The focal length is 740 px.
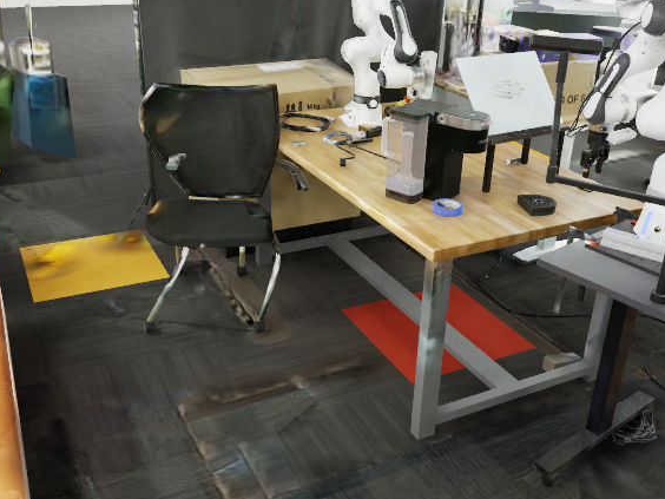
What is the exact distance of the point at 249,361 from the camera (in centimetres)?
294.4

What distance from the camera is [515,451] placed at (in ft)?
8.193

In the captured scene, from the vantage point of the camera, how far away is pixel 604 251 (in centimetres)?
214.1

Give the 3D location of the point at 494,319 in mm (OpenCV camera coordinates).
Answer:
(721, 309, 3284)

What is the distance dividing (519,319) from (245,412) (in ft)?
4.379

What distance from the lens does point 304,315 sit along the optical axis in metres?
3.275

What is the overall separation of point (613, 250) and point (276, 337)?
1.471 meters

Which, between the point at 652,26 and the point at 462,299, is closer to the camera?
the point at 652,26

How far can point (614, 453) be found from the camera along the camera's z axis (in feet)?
8.189

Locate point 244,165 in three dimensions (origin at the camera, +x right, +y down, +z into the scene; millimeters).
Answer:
(-372, -355, 3154)

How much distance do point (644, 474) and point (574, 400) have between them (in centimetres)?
40.9

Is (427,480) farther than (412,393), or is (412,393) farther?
(412,393)

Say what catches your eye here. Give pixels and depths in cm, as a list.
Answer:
- water tank (412, 172): 246.1 cm
- coffee machine (441, 152): 245.2 cm
- coiled black cable (323, 119): 337.6 cm
- dark stand (489, 164): 258.2 cm
- chair (215, 139): 316.2 cm
- whiteboard (499, 92): 263.6 cm

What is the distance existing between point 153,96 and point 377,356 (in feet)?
4.669

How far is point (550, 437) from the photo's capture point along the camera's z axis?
256.7cm

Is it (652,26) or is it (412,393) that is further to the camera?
(412,393)

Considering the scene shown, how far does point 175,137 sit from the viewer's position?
10.490 feet

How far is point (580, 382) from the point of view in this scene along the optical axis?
9.390 feet
